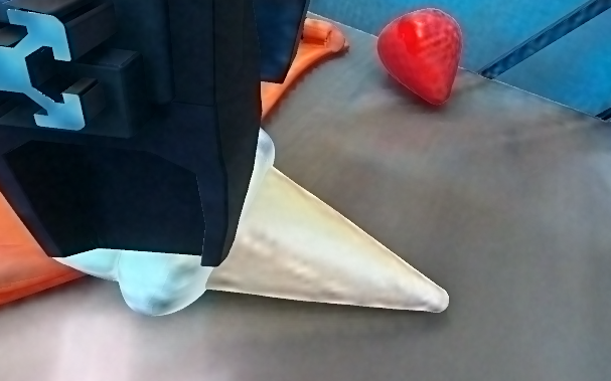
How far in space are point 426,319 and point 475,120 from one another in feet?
0.358

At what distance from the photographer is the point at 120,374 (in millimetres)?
105

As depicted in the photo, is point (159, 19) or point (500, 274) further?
point (500, 274)

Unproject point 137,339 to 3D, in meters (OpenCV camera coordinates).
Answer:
(-0.031, 0.028, 0.110)

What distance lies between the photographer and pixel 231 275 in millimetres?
100

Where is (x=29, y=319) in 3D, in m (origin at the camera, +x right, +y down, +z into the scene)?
(-0.051, 0.023, 0.113)

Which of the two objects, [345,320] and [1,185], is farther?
[345,320]

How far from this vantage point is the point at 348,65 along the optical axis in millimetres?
214

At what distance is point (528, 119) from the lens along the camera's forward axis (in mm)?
196

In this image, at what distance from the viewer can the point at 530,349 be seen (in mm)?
109

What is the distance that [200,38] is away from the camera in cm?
4.4

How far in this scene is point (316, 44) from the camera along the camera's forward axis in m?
0.219

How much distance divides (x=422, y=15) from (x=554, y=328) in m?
0.133

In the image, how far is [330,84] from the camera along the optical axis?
197 mm

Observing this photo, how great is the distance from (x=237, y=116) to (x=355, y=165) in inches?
4.07

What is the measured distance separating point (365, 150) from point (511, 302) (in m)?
0.074
